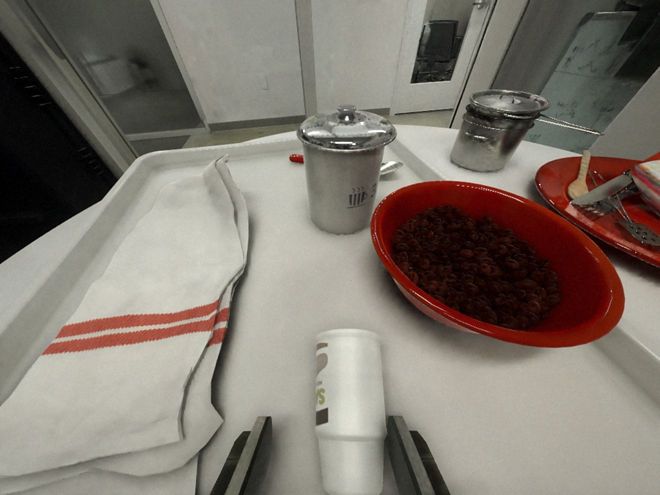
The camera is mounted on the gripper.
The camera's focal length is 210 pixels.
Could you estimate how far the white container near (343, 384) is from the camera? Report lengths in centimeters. 11.1 cm.
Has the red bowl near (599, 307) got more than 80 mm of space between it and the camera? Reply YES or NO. YES.
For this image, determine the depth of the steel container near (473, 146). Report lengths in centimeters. 32.4 cm.
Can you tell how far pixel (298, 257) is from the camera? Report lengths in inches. 8.8 in.
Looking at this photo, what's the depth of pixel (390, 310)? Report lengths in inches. 7.1 in.
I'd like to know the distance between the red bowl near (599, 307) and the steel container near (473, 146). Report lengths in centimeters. 28.4 cm.
